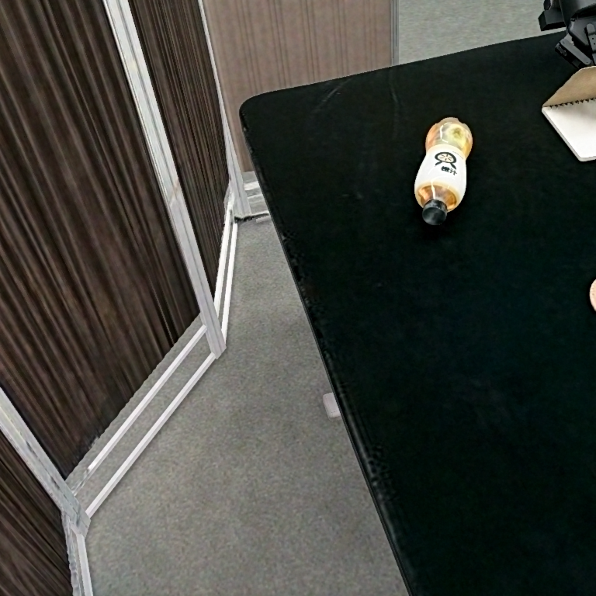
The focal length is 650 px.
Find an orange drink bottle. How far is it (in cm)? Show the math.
Position in the image: (439, 175)
Endpoints: (423, 160), (465, 167)
Size in pixels = sqrt((465 - 423)^2 + (167 - 160)^2) = 43 px
Real size: about 5.7 cm
Distance = focal length * real size / size in pixels = 650 * 5.7 / 43 = 86.2 cm
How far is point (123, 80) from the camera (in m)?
1.188
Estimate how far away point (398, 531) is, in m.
0.590
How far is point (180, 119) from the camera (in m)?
1.458
